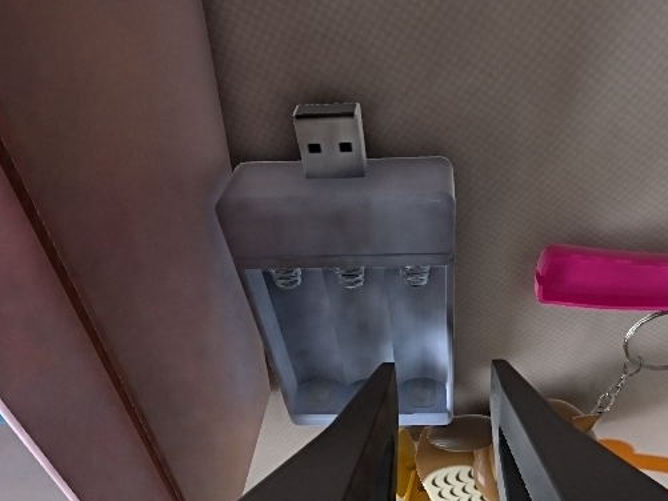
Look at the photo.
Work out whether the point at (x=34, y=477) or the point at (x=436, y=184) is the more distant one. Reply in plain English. In terms of distance to the camera, between the point at (x=34, y=477) and the point at (x=436, y=184) the larger belongs to the point at (x=34, y=477).
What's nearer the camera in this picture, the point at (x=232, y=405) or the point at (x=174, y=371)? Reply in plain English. Between the point at (x=232, y=405) and the point at (x=174, y=371), the one more in the foreground is the point at (x=174, y=371).
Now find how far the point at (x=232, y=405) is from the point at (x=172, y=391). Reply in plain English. The point at (x=172, y=391) and the point at (x=232, y=405) are 37 millimetres apart.
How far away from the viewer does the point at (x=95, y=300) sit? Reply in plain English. The picture puts the point at (x=95, y=300) at a depth of 70 millimetres.
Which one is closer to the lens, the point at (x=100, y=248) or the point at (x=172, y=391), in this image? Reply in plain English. Of the two, the point at (x=100, y=248) and the point at (x=172, y=391), the one nearest the camera is the point at (x=100, y=248).
